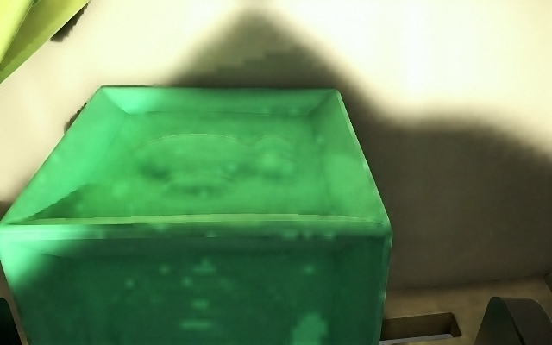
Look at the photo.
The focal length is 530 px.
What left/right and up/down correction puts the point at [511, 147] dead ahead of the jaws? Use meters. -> right 0.059, then up 0.010
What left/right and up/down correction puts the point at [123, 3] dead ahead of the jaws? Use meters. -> left 0.026, then up 0.043
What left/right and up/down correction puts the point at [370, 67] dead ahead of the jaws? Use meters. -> right 0.025, then up 0.030
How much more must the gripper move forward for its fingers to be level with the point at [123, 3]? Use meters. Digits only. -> 0.035
